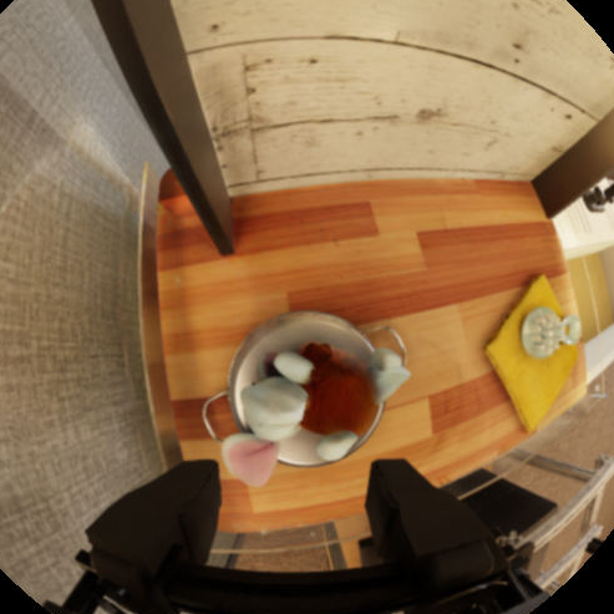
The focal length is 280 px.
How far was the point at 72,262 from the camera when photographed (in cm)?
12.1

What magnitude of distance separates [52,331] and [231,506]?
0.510ft

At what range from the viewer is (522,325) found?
0.18 meters

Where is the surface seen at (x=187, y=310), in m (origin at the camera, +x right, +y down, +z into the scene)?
(-0.079, 0.003, 0.170)

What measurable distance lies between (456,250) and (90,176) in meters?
0.28

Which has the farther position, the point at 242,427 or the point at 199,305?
the point at 199,305

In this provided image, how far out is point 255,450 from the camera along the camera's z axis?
0.395 feet

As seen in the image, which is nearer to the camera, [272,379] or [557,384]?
[272,379]

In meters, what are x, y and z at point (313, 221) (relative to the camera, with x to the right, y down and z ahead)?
(0.005, -0.060, 0.187)

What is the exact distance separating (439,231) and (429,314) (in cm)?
6.7

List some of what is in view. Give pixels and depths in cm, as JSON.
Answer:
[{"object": "plush toy", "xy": [319, 385], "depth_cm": 11.3}, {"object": "light blue brush", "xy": [548, 334], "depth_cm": 15.2}, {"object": "yellow towel", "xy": [523, 386], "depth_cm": 16.8}]

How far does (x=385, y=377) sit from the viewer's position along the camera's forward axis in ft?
0.36

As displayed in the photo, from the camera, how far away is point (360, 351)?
0.14 meters

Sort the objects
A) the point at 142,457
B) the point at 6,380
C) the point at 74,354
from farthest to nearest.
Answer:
the point at 142,457
the point at 74,354
the point at 6,380

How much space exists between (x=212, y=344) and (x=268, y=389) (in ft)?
0.24

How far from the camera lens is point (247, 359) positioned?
0.453 ft

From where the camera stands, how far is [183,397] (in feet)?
0.53

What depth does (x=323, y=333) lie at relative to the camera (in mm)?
143
